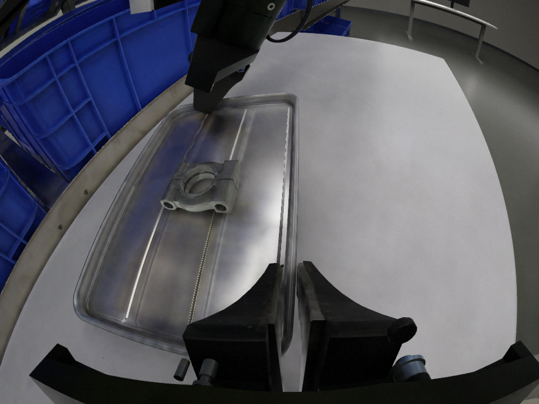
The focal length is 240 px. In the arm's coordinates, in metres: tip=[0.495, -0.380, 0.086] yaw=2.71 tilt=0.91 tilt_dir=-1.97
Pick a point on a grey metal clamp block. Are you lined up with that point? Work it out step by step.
Grey metal clamp block: pixel (185, 179)
Going straight down, the gripper lands at: (292, 300)
Gap right in the image: about -0.073 m
Gap up in the image: about 0.069 m
Image right, in the arm's axes = (cos(yaw), sin(yaw)) = (cos(2.71), sin(2.71)) = (-0.908, 0.418)
Image up, in the arm's axes = (-sin(yaw), cos(yaw)) = (-0.418, -0.908)
Move = gap right * image right + gap up * image up = -0.073 * (-0.908, 0.418) + 0.069 * (-0.418, -0.908) = (0.037, -0.093) m
Goal = tip + move = (0.495, -0.380) + (0.037, -0.093) = (0.532, -0.473) m
Length of the move = sqrt(0.037^2 + (-0.093)^2) = 0.100 m
Lined up (within 0.02 m)? 0.100 >= 0.02, so no
